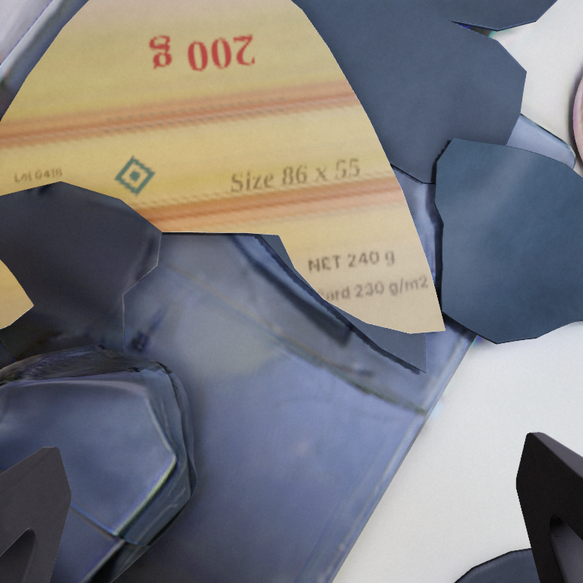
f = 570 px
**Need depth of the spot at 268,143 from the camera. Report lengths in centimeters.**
27cm

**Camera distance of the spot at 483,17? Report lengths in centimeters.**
28cm

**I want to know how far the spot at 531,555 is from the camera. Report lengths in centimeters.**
27cm

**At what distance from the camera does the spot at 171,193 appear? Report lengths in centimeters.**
26cm

